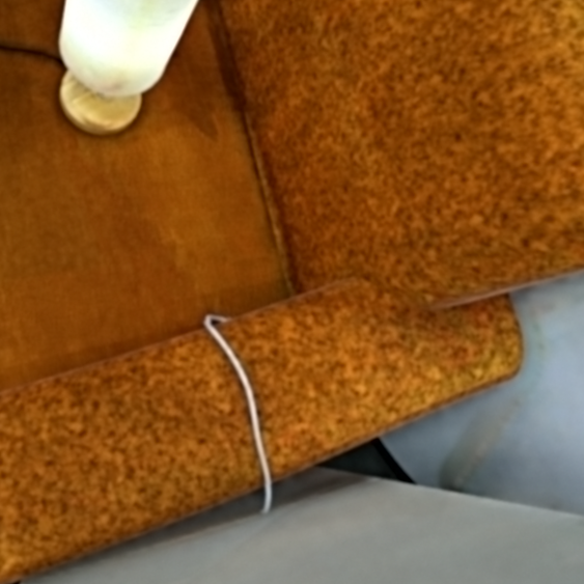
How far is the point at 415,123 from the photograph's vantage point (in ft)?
2.536

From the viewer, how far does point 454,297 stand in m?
0.810

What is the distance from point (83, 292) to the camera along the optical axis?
0.885 m

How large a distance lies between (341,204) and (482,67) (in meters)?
0.254

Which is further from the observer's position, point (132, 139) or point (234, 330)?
point (132, 139)

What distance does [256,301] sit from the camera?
98.9 cm

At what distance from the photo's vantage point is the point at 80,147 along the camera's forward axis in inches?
35.79

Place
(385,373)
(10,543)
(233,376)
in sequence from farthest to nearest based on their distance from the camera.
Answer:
(385,373) > (233,376) > (10,543)

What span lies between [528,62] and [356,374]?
397mm

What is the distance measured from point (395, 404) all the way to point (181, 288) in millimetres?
336

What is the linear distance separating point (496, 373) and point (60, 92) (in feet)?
2.357

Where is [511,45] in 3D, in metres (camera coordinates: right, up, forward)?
(0.229, 0.261, 0.695)

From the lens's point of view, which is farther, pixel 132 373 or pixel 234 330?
pixel 234 330

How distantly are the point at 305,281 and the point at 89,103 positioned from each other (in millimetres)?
416

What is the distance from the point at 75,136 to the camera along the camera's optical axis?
35.78 inches

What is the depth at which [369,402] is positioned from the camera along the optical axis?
81.5 centimetres

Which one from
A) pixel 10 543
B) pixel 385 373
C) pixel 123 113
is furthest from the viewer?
pixel 123 113

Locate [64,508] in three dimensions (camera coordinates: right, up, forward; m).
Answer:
(-0.243, -0.230, 0.686)

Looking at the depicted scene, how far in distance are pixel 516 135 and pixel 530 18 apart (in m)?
0.123

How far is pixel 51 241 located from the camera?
2.880 ft

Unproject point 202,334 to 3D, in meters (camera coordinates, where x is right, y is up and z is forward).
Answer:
(-0.111, -0.051, 0.793)

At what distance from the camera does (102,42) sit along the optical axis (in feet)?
2.258
